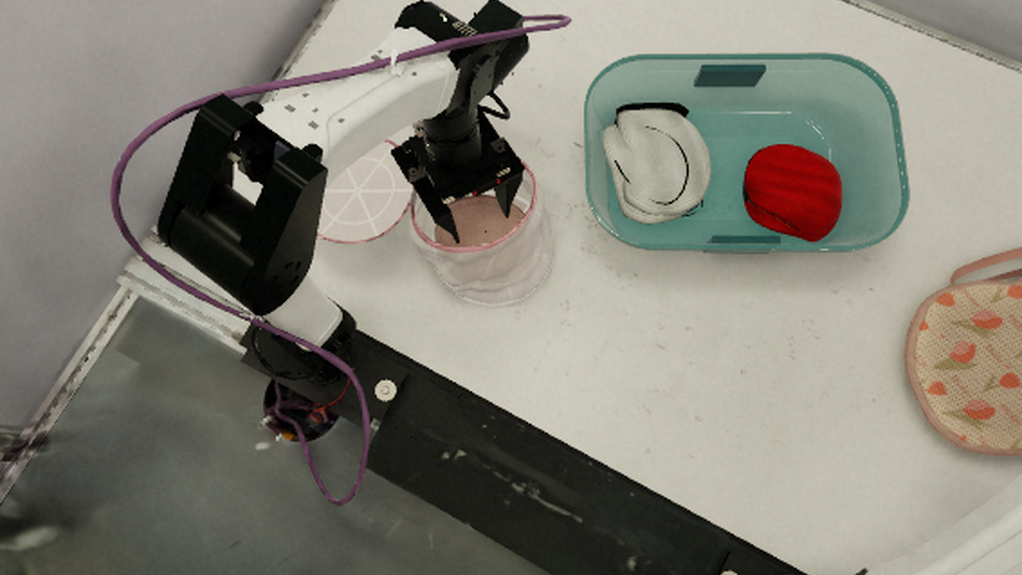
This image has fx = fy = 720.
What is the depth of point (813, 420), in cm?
84.4
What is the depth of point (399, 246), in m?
0.921
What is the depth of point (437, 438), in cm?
85.9
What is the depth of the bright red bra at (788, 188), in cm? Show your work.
Actual span ~ 11.7 cm
Opposite edges: (744, 176), (841, 204)
Span in pixels = sqrt((841 - 744)**2 + (204 - 176)**2) = 101 px
Depth = focal length * actual span / span in pixels = 720 * 11.7 / 101 = 83.4 cm
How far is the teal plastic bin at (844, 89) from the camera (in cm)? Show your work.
Actual span ~ 36.5 cm
Opposite edges: (584, 155), (904, 151)
Span in pixels = sqrt((904 - 584)**2 + (155 - 151)**2) = 320 px
Depth = focal length * actual span / span in pixels = 720 * 36.5 / 320 = 82.1 cm
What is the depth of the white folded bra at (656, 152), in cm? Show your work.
Actual span ~ 15.9 cm
Opposite edges: (643, 103), (675, 219)
Span in pixels = sqrt((675 - 643)**2 + (219 - 103)**2) = 120 px
Depth = focal length * actual span / span in pixels = 720 * 15.9 / 120 = 95.4 cm
